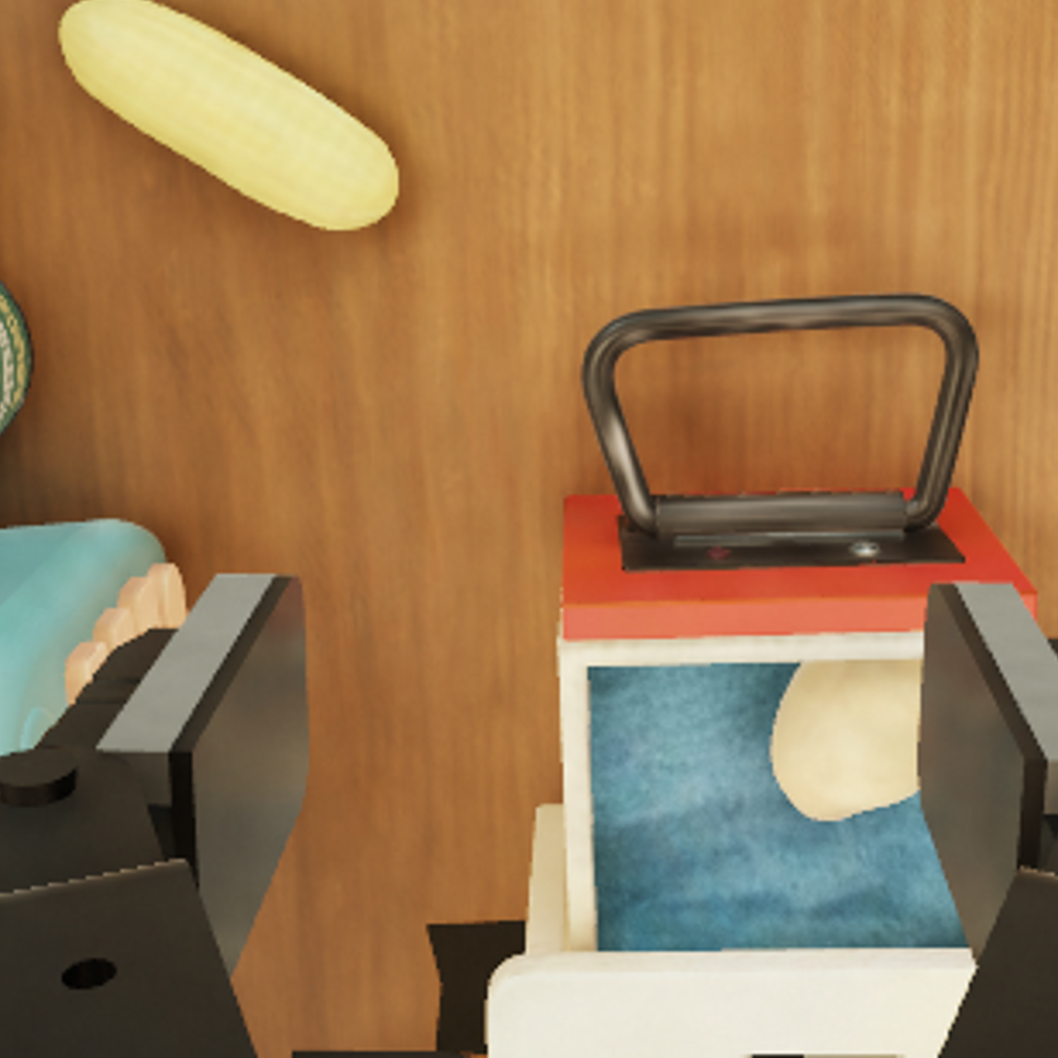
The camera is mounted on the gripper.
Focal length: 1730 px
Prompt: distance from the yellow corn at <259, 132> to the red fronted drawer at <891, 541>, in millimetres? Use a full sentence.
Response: The distance of the yellow corn at <259, 132> from the red fronted drawer at <891, 541> is about 187 millimetres.

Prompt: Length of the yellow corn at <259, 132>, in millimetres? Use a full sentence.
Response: In real life, the yellow corn at <259, 132> is about 92 millimetres long.

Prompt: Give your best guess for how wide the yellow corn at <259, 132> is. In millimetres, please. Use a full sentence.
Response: The breadth of the yellow corn at <259, 132> is about 31 millimetres.

